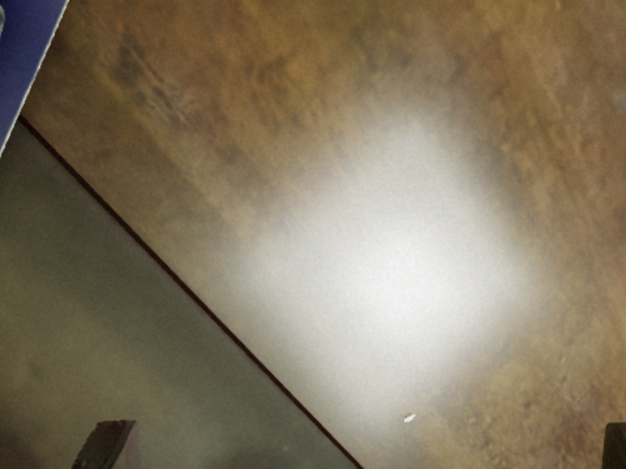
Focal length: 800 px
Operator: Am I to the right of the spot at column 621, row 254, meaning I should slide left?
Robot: no
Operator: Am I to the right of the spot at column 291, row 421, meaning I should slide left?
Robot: yes
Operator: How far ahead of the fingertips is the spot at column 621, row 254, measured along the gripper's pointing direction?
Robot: 39.1 centimeters
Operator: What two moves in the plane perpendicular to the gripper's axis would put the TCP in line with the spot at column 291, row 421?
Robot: left by 4.2 centimeters, down by 16.0 centimeters
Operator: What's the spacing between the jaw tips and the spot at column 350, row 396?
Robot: 33.4 centimeters
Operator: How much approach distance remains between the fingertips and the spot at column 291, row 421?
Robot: 28.1 centimeters
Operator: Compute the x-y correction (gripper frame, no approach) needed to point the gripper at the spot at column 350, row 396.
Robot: left by 0.7 centimeters, down by 15.2 centimeters
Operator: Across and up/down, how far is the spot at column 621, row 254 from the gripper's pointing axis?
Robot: right by 18.4 centimeters, down by 9.1 centimeters
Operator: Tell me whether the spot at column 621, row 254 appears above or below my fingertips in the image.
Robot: above
